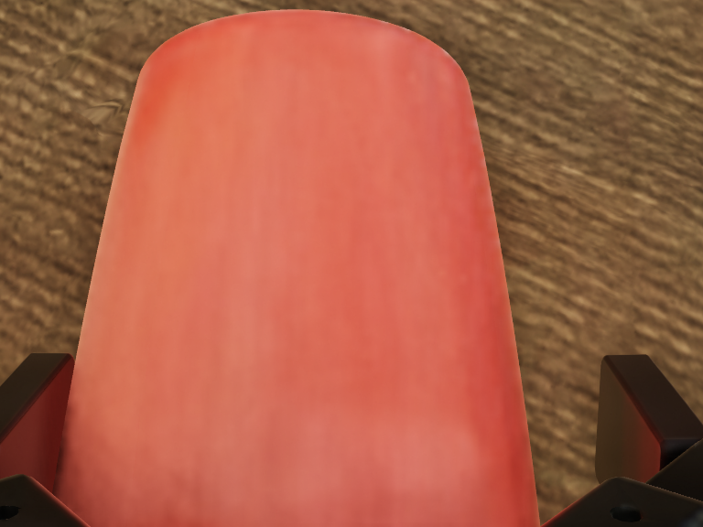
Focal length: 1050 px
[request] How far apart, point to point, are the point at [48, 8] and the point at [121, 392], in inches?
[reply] 4.1 in.
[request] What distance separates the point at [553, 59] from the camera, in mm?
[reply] 212 mm.
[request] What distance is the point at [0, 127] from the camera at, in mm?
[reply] 210 mm.
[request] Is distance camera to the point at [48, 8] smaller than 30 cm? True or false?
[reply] True.
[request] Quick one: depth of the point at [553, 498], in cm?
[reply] 20.2 cm.
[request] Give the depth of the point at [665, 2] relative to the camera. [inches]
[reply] 8.5 in.
